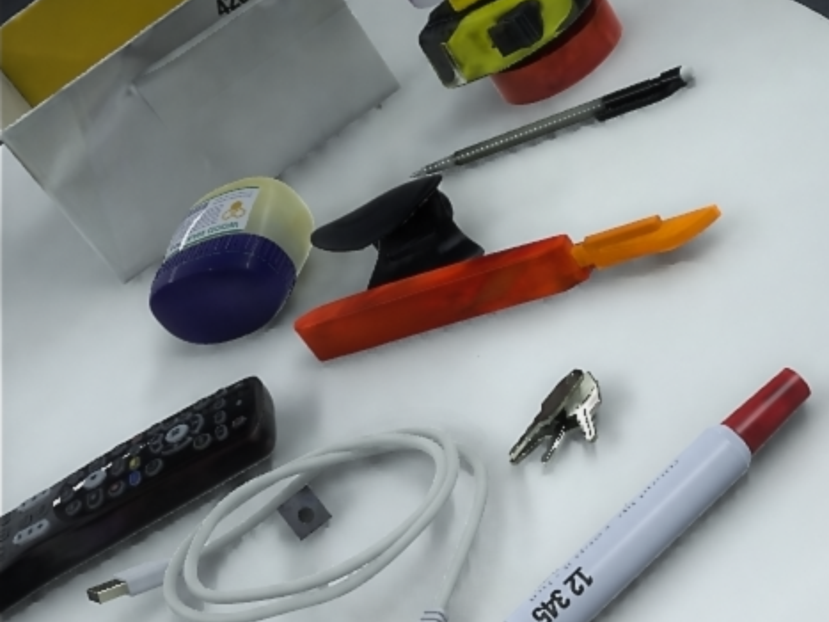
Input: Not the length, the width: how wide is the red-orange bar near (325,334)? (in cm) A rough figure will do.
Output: 2
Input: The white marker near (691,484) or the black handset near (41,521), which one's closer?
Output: white marker
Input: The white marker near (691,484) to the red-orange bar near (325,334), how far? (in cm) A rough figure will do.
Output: 26
